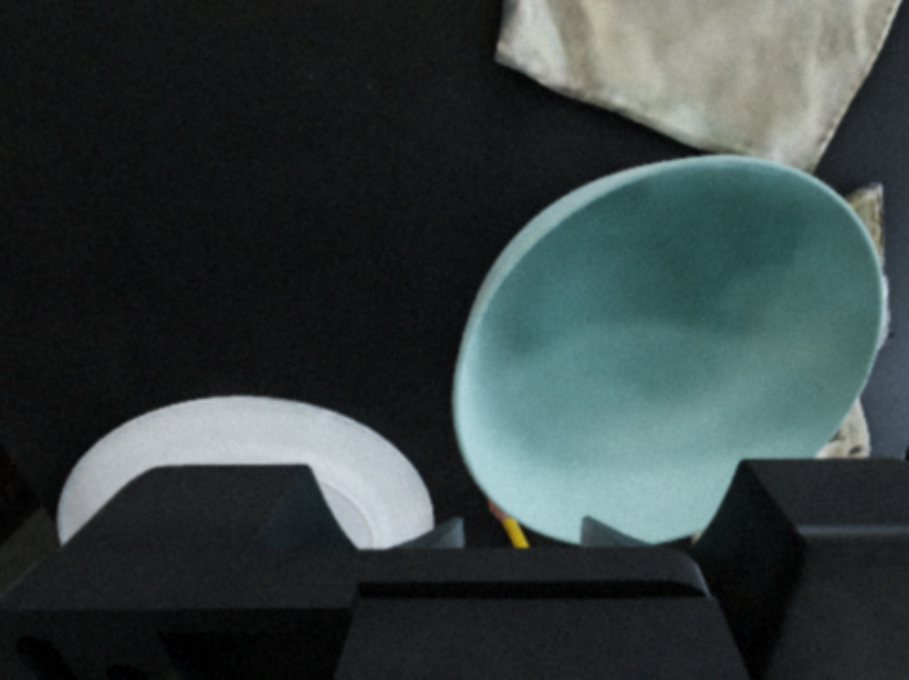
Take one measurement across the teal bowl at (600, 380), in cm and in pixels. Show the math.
True size ≈ 17.4 cm
Edges: (469, 472), (857, 215)
Size in pixels = √((857 - 469)² + (472 - 215)²) = 465 px
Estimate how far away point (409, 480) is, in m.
0.253
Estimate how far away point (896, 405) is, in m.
0.297
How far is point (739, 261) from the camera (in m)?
0.217
